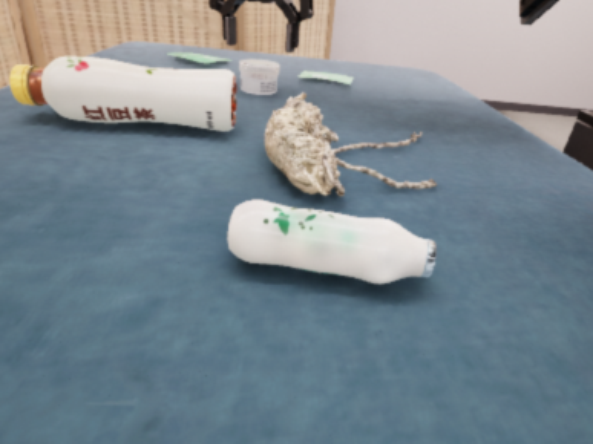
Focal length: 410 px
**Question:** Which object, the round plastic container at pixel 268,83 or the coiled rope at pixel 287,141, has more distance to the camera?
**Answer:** The round plastic container.

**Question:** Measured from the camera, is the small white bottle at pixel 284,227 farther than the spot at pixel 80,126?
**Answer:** No.

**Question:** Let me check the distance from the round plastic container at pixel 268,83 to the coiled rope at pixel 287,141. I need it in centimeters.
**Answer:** 30.4 centimeters.

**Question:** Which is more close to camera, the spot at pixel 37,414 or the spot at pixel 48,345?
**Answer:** The spot at pixel 37,414.

